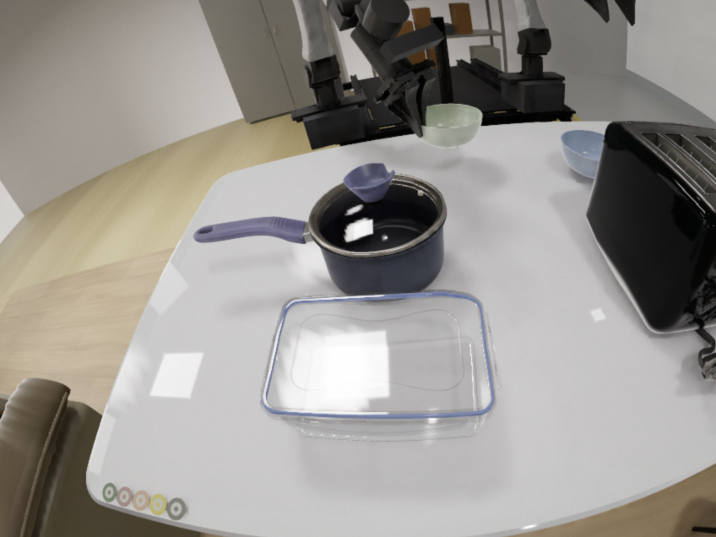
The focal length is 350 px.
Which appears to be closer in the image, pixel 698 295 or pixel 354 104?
pixel 698 295

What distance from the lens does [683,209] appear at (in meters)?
0.236

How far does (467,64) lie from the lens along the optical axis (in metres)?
1.377

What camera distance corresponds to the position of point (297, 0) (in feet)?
1.986

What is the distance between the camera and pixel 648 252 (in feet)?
0.993

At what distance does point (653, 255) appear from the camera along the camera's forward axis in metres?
0.292

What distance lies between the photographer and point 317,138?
85.0 centimetres

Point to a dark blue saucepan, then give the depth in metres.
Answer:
(387, 277), 0.389 metres

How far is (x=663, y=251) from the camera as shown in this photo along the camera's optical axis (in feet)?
0.903

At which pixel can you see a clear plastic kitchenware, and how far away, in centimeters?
(344,356), 29.7 centimeters

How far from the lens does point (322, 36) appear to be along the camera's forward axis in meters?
0.689

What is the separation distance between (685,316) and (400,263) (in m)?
0.332

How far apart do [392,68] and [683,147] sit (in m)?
0.432

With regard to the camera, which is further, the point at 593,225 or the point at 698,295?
the point at 593,225

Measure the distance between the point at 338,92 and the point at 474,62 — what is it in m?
0.700

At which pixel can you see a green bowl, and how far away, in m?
(458, 128), 0.528 m

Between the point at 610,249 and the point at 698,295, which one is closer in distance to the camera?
the point at 698,295

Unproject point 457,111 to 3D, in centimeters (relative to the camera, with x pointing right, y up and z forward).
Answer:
(19.2, 30.0, 61.7)

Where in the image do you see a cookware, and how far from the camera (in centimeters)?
(364, 207), 39.6 centimeters

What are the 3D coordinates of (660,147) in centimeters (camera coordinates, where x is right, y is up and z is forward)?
(37.6, 15.5, 30.9)

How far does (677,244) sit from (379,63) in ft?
1.524
